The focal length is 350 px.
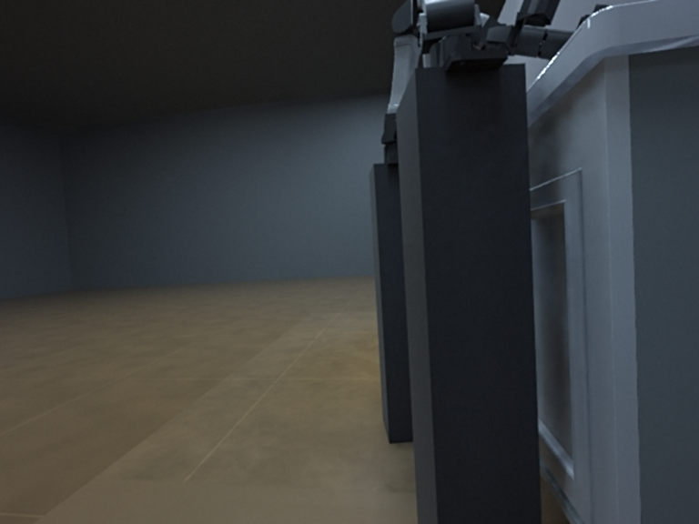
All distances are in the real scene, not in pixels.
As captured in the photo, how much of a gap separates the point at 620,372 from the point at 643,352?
2.9 cm

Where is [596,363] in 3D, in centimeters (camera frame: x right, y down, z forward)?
(27.2, 11.2, 38.4)

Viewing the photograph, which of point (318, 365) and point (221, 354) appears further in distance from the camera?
point (221, 354)

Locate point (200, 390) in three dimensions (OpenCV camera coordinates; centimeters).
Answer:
(-61.6, 53.3, 144.0)

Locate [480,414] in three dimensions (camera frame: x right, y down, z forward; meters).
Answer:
(0.171, 0.199, 0.455)

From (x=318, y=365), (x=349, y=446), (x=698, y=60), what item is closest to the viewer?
(x=698, y=60)

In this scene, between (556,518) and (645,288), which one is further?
(556,518)

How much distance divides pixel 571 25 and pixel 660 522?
77.66 inches

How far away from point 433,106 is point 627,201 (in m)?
0.23

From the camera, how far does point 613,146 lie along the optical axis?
0.34 metres

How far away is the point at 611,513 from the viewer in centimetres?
37.1

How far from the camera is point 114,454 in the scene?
1002mm

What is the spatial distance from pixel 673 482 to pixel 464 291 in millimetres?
274

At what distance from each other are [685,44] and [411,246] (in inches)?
14.28

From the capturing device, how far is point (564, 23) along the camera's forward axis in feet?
5.45

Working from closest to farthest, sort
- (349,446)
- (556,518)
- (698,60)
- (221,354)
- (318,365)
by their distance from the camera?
(698,60) → (556,518) → (349,446) → (318,365) → (221,354)

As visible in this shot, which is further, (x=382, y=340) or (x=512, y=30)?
(x=382, y=340)

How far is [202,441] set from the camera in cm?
104.0

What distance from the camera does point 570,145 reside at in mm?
416

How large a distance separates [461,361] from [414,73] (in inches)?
14.60

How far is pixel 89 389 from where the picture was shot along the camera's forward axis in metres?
1.53

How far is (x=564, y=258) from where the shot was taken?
0.46 meters

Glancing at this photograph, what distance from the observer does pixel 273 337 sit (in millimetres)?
2282
